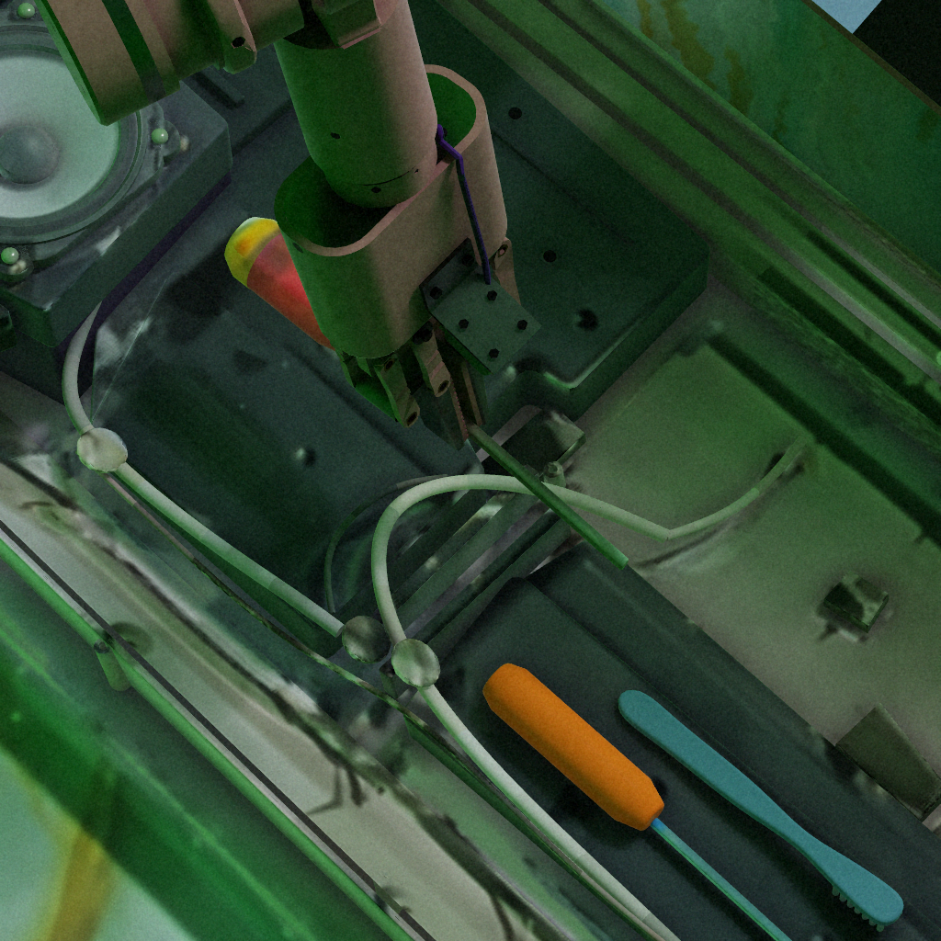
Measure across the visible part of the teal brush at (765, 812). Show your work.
Actual size ~ 15.2 cm
Edge pixels: (620, 696), (897, 919)
Apparent size = sqrt((897 - 620)**2 + (919 - 696)**2) = 356 px
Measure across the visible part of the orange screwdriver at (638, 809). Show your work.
Actual size ~ 1.9 cm
Edge pixels: (626, 824), (656, 790)
Apparent size = sqrt((656 - 626)**2 + (824 - 790)**2) = 45 px
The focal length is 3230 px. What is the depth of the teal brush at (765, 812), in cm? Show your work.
Distance = focal length * actual size / apparent size = 3230 * 15.2 / 356 = 137.9 cm
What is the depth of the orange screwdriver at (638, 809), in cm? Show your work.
Distance = focal length * actual size / apparent size = 3230 * 1.9 / 45 = 136.4 cm
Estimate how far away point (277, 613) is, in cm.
142.4
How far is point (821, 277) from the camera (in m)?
1.468
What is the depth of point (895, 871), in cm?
137.0
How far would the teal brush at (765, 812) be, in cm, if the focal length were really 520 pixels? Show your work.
Distance = focal length * actual size / apparent size = 520 * 15.2 / 356 = 22.2 cm
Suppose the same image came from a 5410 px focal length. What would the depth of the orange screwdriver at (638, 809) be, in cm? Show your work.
Distance = focal length * actual size / apparent size = 5410 * 1.9 / 45 = 228.4 cm
